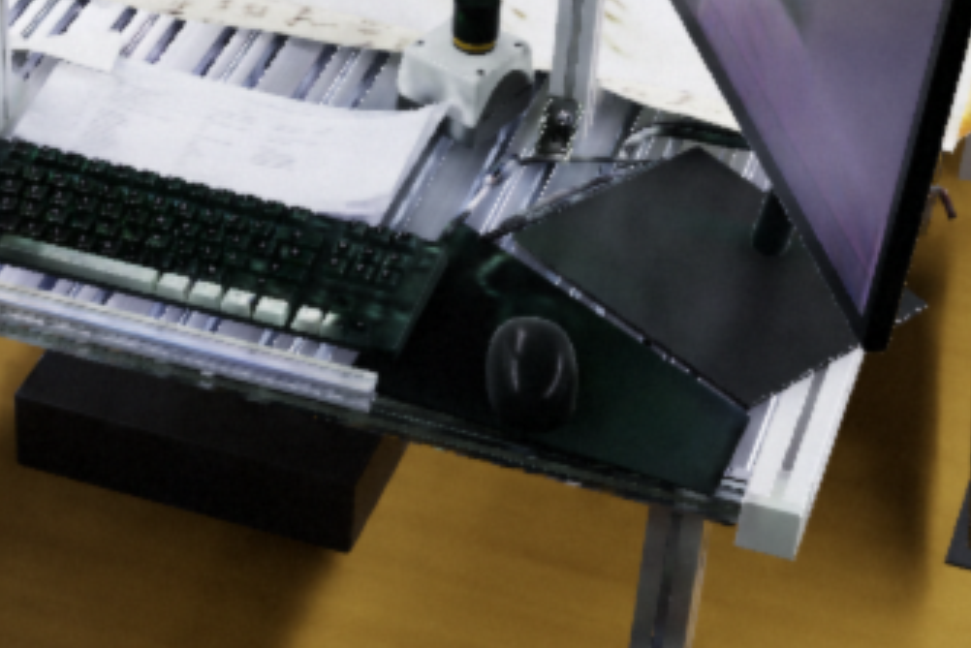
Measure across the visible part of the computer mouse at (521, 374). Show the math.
Real size ~ 6.1 cm
Opposite edges: (486, 374), (578, 374)
Apparent size = 578 - 486 = 92 px
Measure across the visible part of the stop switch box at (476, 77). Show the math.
Real size ~ 9.3 cm
Opposite edges: (427, 33), (519, 115)
Apparent size = sqrt((519 - 427)**2 + (115 - 33)**2) = 123 px
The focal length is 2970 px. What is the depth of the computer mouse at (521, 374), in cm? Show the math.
Distance from the camera = focal length * real size / apparent size = 2970 * 6.1 / 92 = 196.9 cm
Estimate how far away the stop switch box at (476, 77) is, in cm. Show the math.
Distance from the camera = focal length * real size / apparent size = 2970 * 9.3 / 123 = 224.6 cm
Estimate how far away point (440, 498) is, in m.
3.024
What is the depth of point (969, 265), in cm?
340.8
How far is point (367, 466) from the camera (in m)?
2.920
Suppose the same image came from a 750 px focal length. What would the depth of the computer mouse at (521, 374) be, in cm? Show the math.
Distance from the camera = focal length * real size / apparent size = 750 * 6.1 / 92 = 49.7 cm
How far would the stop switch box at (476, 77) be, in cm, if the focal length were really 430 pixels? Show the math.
Distance from the camera = focal length * real size / apparent size = 430 * 9.3 / 123 = 32.5 cm
